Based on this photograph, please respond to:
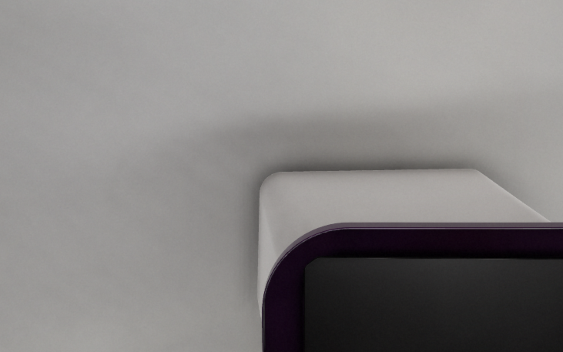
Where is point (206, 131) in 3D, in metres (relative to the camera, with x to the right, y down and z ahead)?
(-0.026, -0.015, 0.303)

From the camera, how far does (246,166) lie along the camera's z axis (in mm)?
309

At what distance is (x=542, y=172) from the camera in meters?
0.327

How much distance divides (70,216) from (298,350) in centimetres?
12.3

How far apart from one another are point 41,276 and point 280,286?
0.133 m

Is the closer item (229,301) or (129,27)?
(129,27)

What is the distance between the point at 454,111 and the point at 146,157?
108 mm

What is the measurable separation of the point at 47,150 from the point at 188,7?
0.218 feet

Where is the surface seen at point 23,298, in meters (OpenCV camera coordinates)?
(-0.090, 0.043, 0.312)

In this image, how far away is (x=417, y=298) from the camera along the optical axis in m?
0.209

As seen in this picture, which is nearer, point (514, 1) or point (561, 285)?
point (561, 285)

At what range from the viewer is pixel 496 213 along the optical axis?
0.269 meters

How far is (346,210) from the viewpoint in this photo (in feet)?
0.881

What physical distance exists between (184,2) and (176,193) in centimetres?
6.5

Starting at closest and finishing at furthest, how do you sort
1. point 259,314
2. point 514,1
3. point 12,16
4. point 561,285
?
point 561,285, point 12,16, point 514,1, point 259,314

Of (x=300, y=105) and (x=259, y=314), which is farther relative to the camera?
(x=259, y=314)

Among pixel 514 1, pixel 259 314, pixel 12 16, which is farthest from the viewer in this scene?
pixel 259 314

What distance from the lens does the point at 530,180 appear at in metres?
0.327

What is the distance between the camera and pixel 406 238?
20.5 centimetres

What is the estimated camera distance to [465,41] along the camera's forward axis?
307mm

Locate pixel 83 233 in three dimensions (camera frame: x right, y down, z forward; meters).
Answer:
(-0.068, 0.020, 0.308)

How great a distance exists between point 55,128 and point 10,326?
74mm

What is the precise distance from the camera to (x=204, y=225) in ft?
1.029
